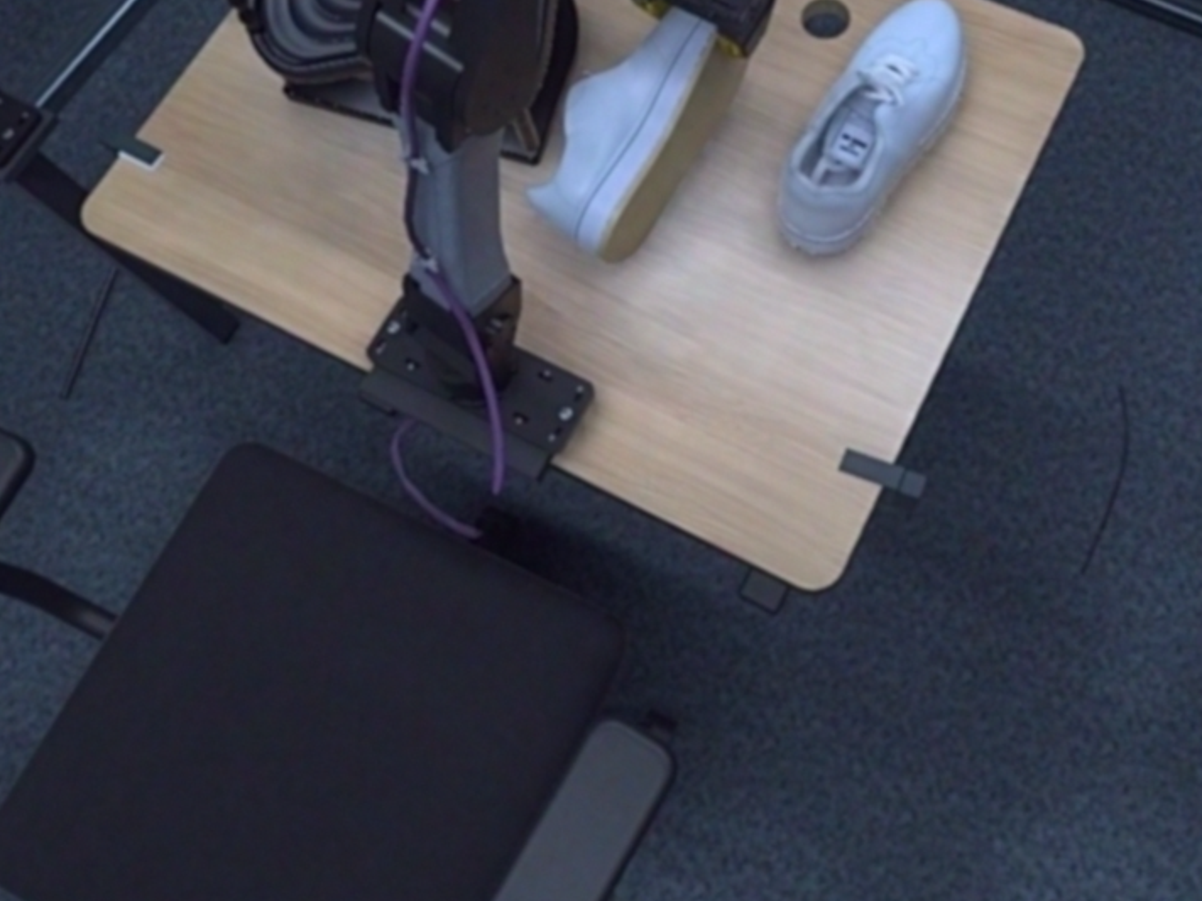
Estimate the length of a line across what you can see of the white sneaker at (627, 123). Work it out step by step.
True span ~ 12.6 cm
Endpoints: (571, 88), (691, 163)
Span in the image = sqrt((691 - 571)**2 + (163 - 88)**2) = 142 px
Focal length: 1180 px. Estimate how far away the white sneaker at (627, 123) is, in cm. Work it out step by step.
Distance = focal length * true span / span in the image = 1180 * 12.6 / 142 = 104.7 cm
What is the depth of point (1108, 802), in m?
1.451
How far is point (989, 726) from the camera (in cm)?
148.9
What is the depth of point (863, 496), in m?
0.995
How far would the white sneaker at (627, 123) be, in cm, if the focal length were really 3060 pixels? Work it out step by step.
Distance = focal length * true span / span in the image = 3060 * 12.6 / 142 = 271.5 cm
